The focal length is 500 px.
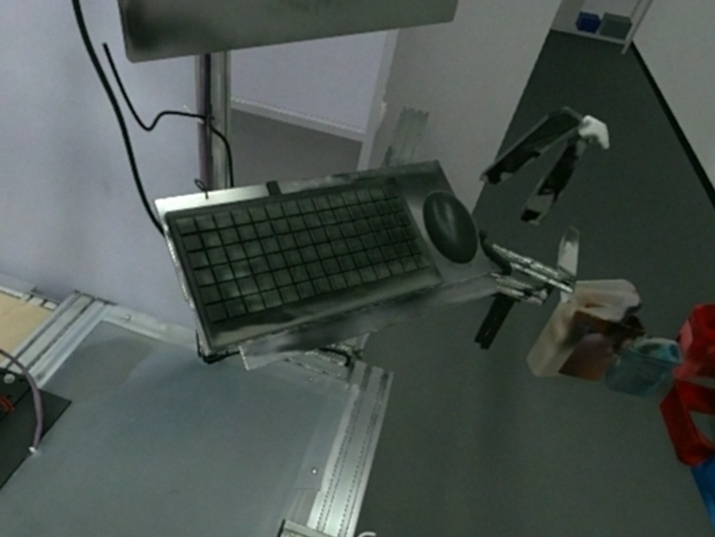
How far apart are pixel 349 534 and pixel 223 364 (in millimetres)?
331

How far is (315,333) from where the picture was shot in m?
0.516

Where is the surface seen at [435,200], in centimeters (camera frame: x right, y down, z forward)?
(9.2, -8.0, 63.9)

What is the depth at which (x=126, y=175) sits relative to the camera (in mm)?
696

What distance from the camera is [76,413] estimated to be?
679 millimetres

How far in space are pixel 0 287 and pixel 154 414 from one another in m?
0.437

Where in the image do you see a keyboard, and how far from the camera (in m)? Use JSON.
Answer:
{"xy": [368, 238], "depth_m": 0.578}

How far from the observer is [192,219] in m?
0.488

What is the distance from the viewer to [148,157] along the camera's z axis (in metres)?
0.671

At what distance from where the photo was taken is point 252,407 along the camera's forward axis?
0.751 m

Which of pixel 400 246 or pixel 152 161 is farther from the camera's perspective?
pixel 152 161

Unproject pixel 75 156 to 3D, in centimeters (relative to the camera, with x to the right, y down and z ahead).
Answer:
(-41.1, -16.2, 69.5)

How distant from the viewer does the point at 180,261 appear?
473 mm

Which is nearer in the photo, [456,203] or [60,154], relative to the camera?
[456,203]

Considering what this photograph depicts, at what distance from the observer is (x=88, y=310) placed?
2.744ft

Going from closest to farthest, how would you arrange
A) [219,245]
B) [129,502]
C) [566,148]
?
1. [219,245]
2. [129,502]
3. [566,148]

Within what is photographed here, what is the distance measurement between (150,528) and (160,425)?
15.1 centimetres

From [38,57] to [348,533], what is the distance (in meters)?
0.738
